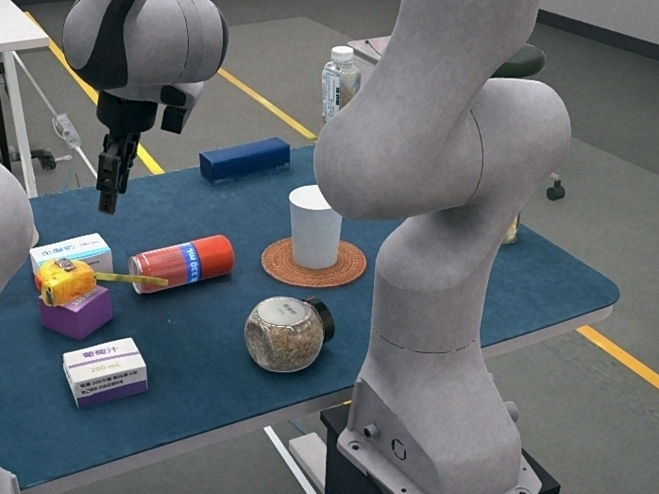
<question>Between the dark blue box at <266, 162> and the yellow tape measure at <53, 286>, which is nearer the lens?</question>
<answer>the yellow tape measure</answer>
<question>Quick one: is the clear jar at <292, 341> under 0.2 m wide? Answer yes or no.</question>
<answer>yes</answer>
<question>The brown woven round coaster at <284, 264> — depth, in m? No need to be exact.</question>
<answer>1.3 m</answer>
